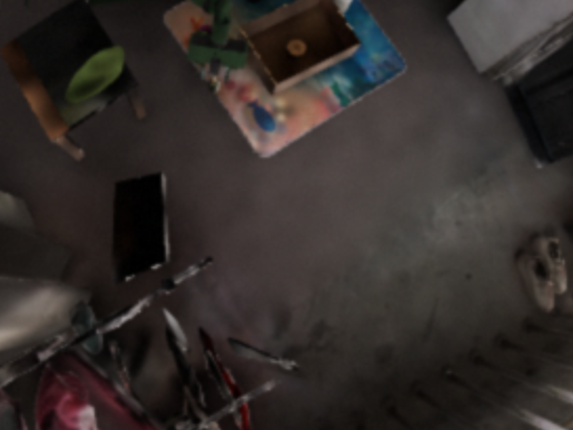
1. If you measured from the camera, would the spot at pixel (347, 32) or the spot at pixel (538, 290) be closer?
The spot at pixel (347, 32).
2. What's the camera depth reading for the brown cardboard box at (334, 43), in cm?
173 cm.
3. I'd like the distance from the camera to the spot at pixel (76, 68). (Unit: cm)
166 cm.
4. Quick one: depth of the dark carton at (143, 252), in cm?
188 cm.
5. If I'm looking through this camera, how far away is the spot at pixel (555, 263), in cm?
219 cm.
